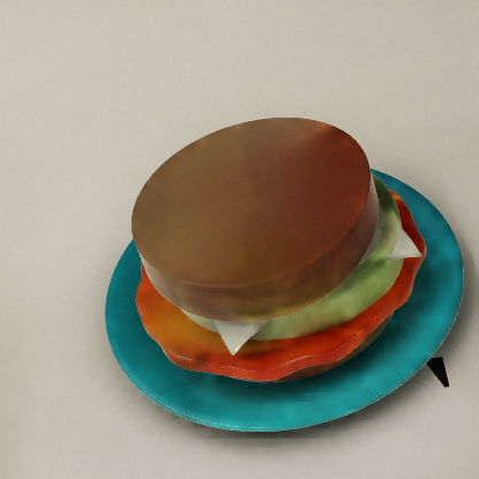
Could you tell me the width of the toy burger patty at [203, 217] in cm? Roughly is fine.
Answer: 6
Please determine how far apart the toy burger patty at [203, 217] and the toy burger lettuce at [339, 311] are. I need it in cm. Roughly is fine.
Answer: 4
